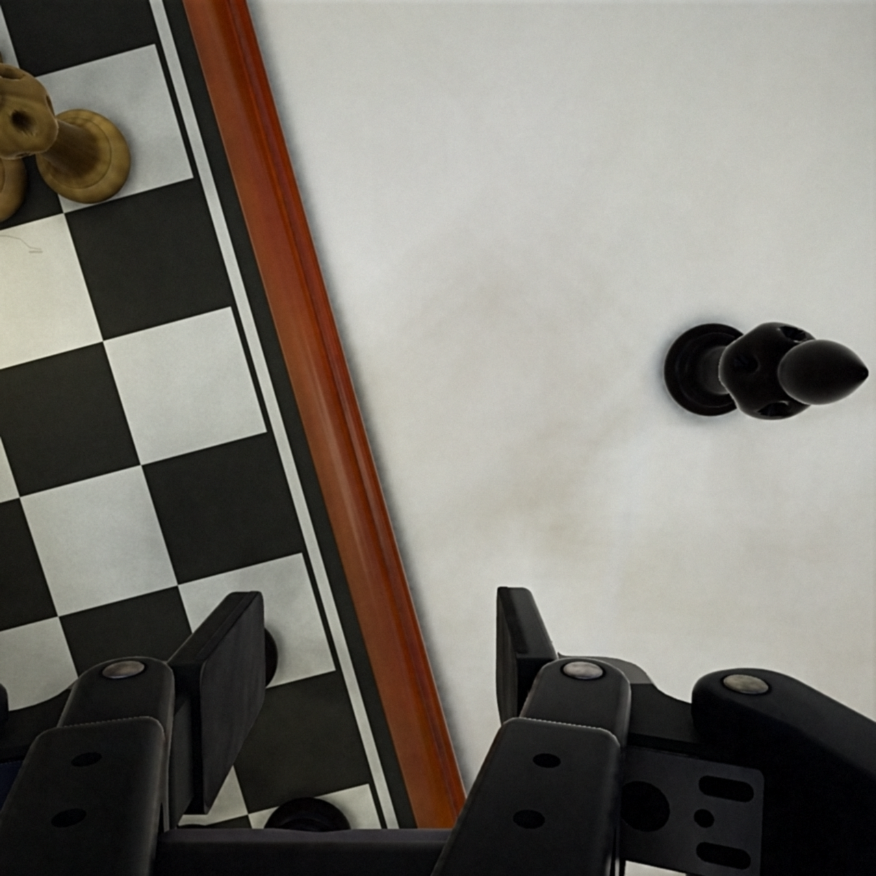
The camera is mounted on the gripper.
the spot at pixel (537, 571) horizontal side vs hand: right
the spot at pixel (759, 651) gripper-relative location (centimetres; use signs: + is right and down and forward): +12, +4, +11
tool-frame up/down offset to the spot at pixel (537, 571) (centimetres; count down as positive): +2
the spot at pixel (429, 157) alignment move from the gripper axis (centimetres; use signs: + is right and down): +1, -12
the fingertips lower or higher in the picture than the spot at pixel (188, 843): higher
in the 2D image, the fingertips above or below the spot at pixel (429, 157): below
